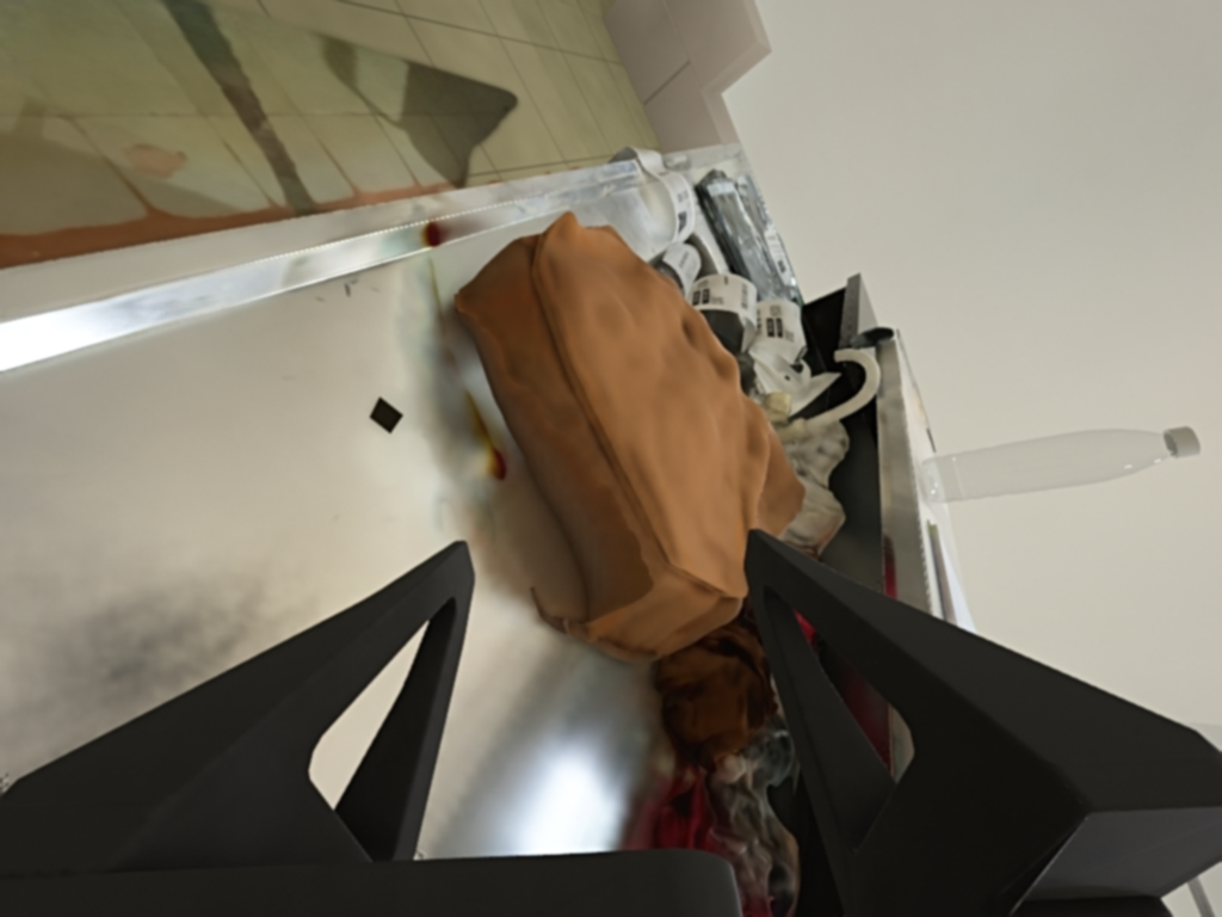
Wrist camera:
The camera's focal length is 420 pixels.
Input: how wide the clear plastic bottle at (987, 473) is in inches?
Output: 2 inches
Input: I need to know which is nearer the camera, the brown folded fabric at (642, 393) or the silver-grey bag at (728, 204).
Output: the brown folded fabric
